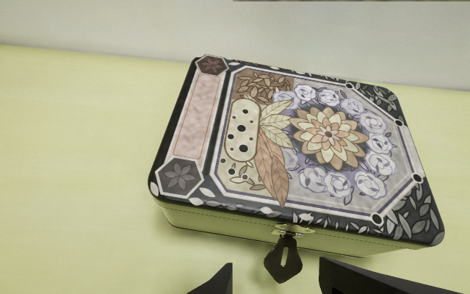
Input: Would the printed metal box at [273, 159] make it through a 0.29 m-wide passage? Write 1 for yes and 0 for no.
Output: 1
